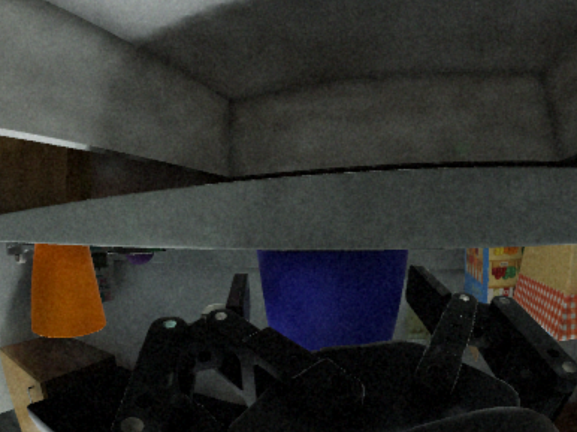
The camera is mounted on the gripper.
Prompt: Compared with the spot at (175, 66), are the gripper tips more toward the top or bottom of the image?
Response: bottom

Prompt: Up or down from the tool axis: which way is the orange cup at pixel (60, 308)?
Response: down

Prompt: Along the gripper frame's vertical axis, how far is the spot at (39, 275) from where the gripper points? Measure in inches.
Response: down by 1.0

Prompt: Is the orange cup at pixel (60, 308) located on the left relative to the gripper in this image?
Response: yep

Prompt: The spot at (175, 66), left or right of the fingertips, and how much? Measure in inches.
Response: left by 4.8

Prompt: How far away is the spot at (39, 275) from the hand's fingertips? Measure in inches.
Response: 8.9

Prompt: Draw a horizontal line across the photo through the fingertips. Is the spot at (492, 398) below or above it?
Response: below

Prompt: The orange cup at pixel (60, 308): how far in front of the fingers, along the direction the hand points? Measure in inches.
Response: 0.9

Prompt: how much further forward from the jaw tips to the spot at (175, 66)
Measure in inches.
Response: 5.3

